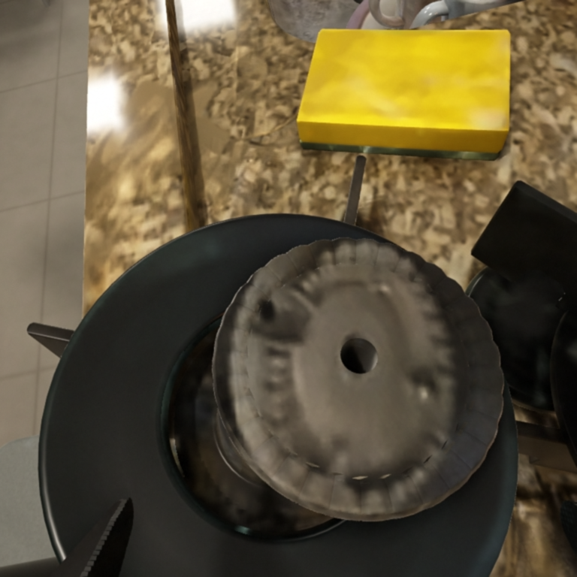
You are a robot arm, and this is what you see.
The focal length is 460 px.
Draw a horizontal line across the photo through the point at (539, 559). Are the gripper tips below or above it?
above
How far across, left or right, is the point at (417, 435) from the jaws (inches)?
right: 0.8
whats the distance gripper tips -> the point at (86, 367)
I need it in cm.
8.9
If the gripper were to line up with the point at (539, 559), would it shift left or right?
right
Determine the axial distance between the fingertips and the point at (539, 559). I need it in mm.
51
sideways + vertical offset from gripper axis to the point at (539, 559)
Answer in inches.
right: 3.4, then down: 3.5
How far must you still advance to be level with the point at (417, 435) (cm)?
1.6
